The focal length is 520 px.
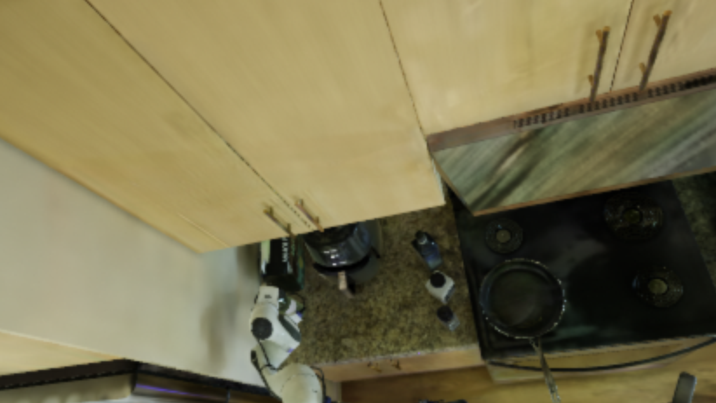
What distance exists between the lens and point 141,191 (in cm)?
127.7

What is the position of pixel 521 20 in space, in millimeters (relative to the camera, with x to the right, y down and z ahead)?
(272, -303, 884)

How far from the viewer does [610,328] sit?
1.778 metres

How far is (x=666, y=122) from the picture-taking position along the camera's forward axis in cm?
114.1

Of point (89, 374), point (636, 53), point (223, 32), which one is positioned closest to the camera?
point (223, 32)

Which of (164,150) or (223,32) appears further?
(164,150)

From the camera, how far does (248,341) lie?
1917 mm

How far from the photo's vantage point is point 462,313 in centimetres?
196.9

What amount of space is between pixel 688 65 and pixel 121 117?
111.5 cm

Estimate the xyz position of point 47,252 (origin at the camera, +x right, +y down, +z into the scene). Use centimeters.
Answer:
(-67.6, 11.0, 108.6)

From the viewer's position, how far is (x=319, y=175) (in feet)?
4.253

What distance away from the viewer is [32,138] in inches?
40.76

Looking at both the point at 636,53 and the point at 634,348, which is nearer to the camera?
the point at 636,53

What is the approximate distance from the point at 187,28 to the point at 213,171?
18.25 inches

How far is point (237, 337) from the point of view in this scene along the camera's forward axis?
1844 mm

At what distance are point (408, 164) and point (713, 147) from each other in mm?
634

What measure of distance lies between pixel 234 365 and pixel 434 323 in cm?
75.4
